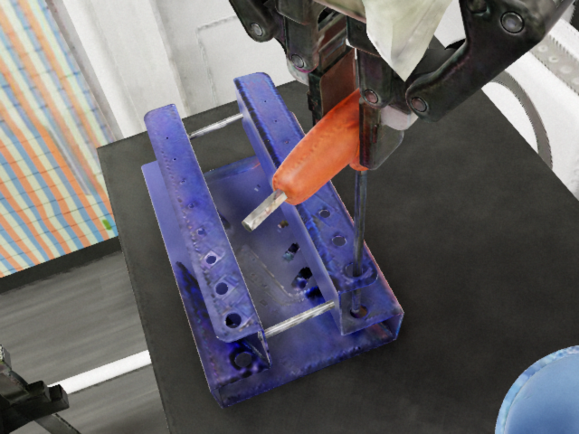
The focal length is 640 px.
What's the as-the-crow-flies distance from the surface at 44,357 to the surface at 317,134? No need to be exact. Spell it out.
one hundred forty-seven centimetres
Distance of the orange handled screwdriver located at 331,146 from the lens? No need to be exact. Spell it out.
twenty-three centimetres
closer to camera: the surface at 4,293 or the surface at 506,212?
the surface at 506,212
